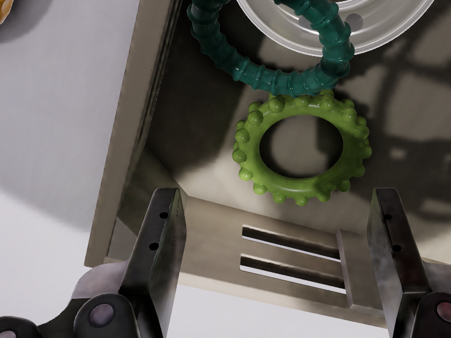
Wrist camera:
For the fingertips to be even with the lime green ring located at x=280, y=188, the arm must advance 6.4 centimeters.
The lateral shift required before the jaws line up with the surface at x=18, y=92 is 12.2 centimeters left.
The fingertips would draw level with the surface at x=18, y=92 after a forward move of 7.7 centimeters.
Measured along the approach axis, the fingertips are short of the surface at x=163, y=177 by 6.9 centimeters.
